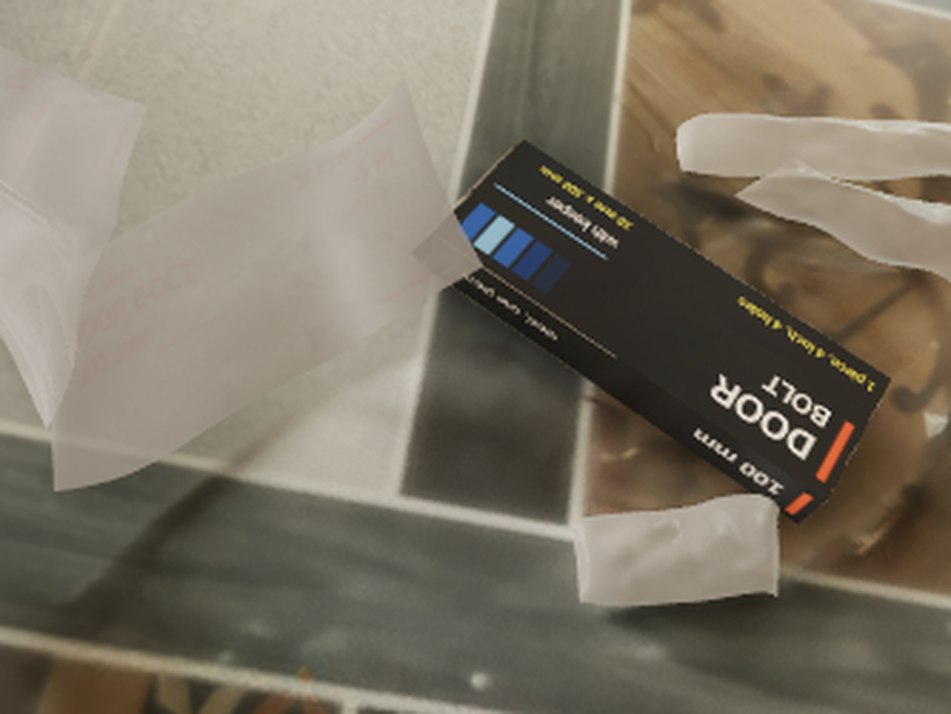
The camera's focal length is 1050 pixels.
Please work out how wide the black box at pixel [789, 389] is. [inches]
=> 2.0 inches
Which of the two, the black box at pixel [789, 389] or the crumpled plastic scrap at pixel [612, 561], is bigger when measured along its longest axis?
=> the black box
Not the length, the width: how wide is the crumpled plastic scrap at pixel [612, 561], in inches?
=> 1.0 inches
